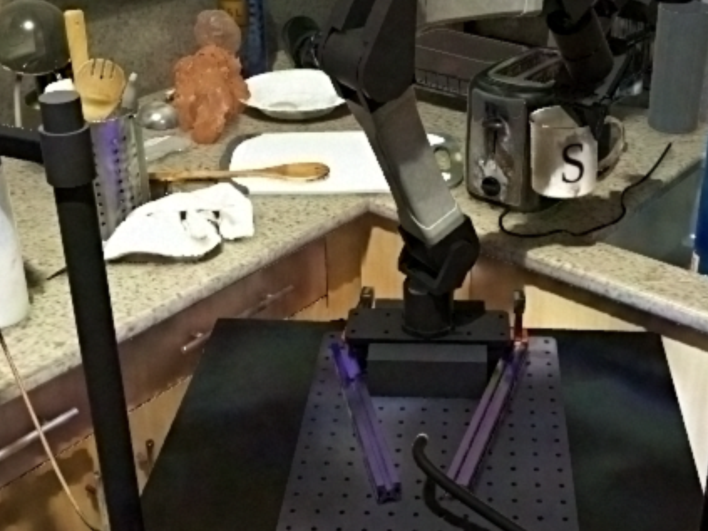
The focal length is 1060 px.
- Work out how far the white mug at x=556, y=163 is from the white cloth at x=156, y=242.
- About 54 cm
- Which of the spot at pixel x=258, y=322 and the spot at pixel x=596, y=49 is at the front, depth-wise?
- The spot at pixel x=596, y=49
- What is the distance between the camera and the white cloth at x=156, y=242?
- About 143 cm
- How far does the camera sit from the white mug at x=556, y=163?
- About 136 cm
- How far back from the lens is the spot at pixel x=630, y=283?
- About 137 cm
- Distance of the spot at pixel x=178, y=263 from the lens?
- About 145 cm
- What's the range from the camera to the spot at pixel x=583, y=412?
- About 124 cm
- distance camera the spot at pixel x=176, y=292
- About 139 cm
